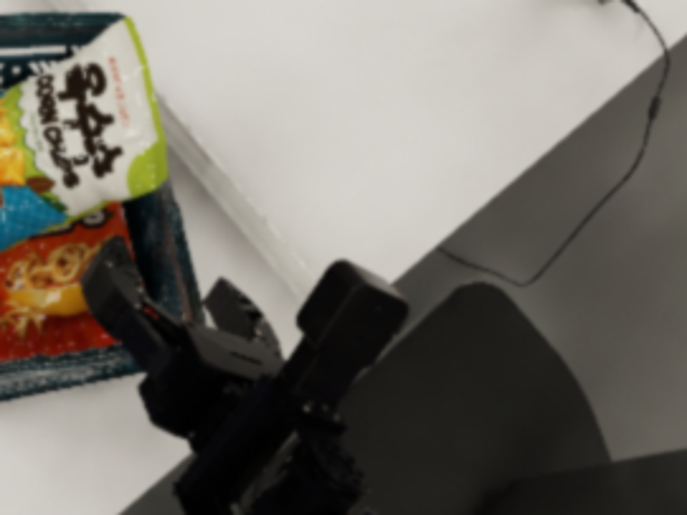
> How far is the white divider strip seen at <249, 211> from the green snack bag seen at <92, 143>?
around 216 millimeters
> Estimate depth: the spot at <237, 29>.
around 1113 millimeters
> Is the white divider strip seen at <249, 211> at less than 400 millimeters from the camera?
no
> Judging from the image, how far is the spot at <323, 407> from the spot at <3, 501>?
around 485 millimeters
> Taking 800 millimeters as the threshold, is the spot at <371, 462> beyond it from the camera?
yes
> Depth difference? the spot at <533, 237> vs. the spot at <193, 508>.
around 1472 millimeters
